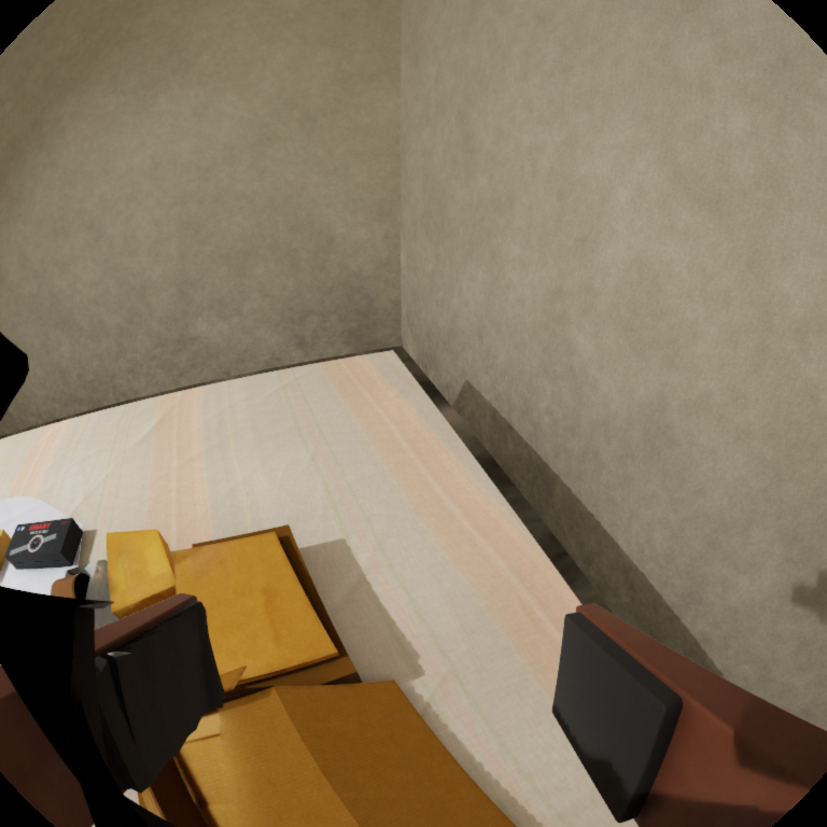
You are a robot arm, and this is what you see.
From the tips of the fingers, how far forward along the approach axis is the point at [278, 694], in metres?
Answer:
About 0.257 metres.
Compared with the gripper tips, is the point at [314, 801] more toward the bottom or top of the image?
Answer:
Bottom.
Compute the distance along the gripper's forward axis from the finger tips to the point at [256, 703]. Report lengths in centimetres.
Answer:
About 24.4 centimetres.
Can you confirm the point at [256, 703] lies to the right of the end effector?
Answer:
No.
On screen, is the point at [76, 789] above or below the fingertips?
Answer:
Below.
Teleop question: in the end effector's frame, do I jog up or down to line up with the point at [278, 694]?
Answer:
Down.
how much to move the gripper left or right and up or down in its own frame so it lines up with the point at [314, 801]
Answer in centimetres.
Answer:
8.1 centimetres to the left, 27.4 centimetres down.
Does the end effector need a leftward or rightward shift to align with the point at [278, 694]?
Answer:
Left.
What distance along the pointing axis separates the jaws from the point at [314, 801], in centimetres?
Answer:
About 17.4 centimetres.
